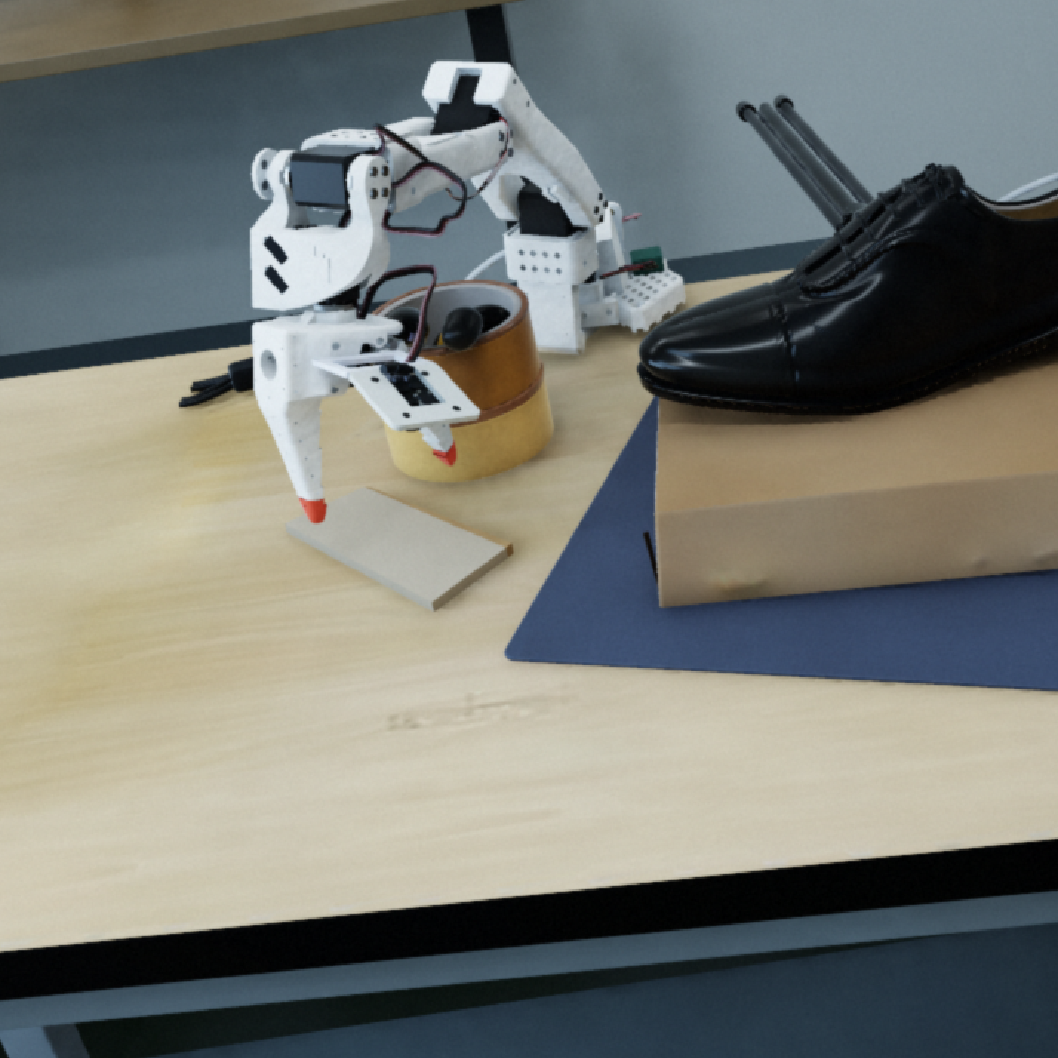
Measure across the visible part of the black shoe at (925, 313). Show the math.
Physical size ≈ 10.0 cm
Edges: (898, 183), (941, 389)
Size in pixels = √((941 − 898)² + (389 − 183)²) = 210 px
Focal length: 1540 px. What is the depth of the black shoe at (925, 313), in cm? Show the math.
Depth = focal length × physical size / size in pixels = 1540 × 10.0 / 210 = 73.3 cm
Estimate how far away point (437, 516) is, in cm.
81.7
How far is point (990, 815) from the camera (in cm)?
56.7
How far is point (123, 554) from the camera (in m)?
0.848
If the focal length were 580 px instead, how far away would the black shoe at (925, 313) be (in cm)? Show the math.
Depth = focal length × physical size / size in pixels = 580 × 10.0 / 210 = 27.6 cm
